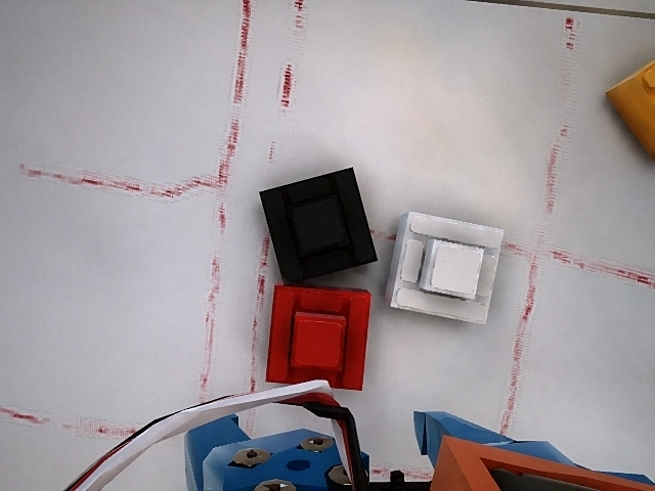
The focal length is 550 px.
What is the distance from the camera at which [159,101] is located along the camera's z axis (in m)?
0.199

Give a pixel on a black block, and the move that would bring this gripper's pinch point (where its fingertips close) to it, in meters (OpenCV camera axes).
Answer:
[301,212], offset (-0.017, -0.059, 0.013)

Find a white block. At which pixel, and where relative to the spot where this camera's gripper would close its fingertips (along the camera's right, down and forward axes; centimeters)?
[433, 271], offset (2.4, -4.1, 1.3)

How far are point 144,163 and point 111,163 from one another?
1.2cm

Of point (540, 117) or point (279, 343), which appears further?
point (540, 117)

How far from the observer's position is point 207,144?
0.654ft

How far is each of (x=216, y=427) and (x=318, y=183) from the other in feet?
0.274

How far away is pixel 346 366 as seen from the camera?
178 mm

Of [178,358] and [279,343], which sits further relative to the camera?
[178,358]

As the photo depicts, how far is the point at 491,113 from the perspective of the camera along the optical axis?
0.656 ft

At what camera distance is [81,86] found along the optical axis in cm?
19.9

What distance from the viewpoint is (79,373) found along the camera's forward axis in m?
0.199

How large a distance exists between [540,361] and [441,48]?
0.391ft

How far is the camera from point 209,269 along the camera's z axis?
199 millimetres

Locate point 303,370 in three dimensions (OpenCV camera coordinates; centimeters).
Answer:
(-0.8, 4.1, 17.8)

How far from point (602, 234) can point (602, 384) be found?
0.178 feet

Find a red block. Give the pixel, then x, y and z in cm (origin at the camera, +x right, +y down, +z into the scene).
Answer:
(333, 333), at (0.2, 2.7, 16.9)

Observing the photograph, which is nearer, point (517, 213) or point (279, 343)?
point (279, 343)

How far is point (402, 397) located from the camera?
0.200 m

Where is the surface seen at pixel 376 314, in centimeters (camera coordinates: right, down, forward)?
(1.8, 2.5, 20.0)
